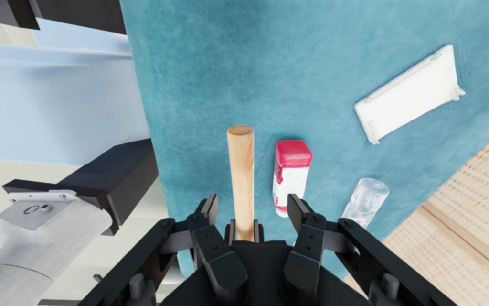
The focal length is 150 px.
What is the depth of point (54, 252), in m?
0.313
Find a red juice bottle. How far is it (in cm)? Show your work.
Position in the image: (284, 181)
Endpoints: (274, 175), (306, 178)
Apparent span = sqrt((306 - 274)^2 + (178 - 175)^2) = 32 px
True span ≈ 6.6 cm
Depth = focal length * true span / apparent span = 150 * 6.6 / 32 = 30.9 cm
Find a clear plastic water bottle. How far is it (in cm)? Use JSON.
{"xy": [362, 209], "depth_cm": 36.2}
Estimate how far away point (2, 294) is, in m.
0.250
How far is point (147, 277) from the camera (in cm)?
7.5
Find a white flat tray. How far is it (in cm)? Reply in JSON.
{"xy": [396, 101], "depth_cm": 27.2}
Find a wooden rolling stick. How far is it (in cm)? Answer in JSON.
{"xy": [241, 146], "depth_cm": 14.0}
